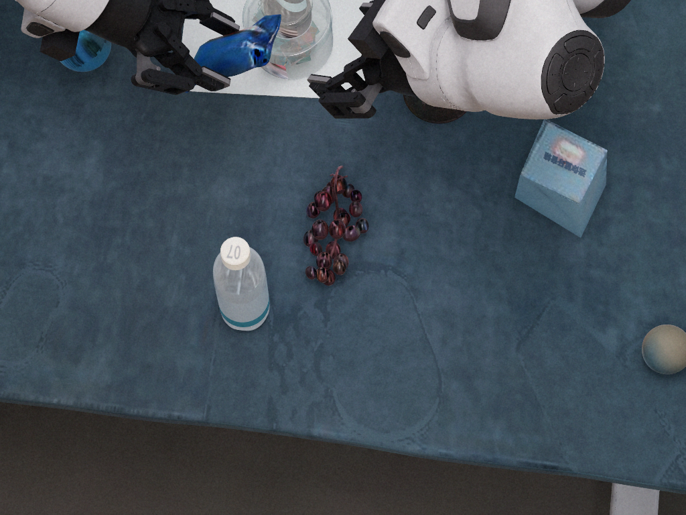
spatial distance the light blue box near (576, 180) to point (345, 513) (metres) ... 0.90
further back: the blue snack packet near (236, 58) or the clear plastic jar near (295, 68) ... clear plastic jar
point (345, 513) camera distance (metres) ... 2.39
farther from viewpoint point (55, 43) vs point (127, 484) ... point (127, 484)
range the clear plastic jar near (295, 68) to the blue snack packet near (236, 58) (metres) ... 0.26
